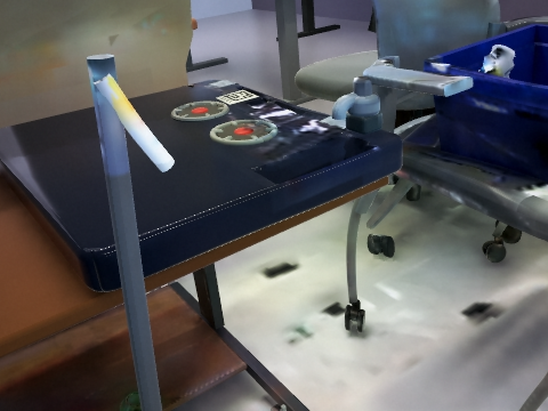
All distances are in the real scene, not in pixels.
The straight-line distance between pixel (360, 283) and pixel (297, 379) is 0.4m.
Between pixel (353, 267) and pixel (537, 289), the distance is 0.5m.
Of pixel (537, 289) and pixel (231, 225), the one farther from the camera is pixel (537, 289).
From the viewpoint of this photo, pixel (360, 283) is 1.5m away.
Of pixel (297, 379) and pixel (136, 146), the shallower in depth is pixel (136, 146).
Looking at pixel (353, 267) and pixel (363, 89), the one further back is pixel (353, 267).
